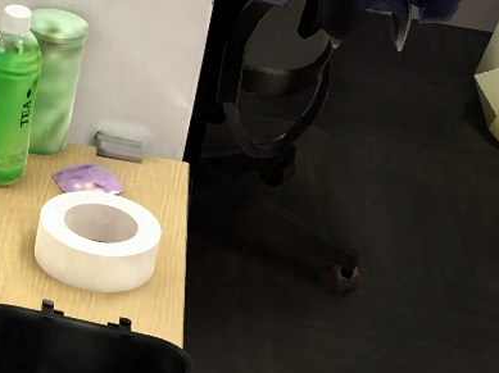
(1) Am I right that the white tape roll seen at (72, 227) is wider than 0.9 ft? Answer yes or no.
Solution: No.
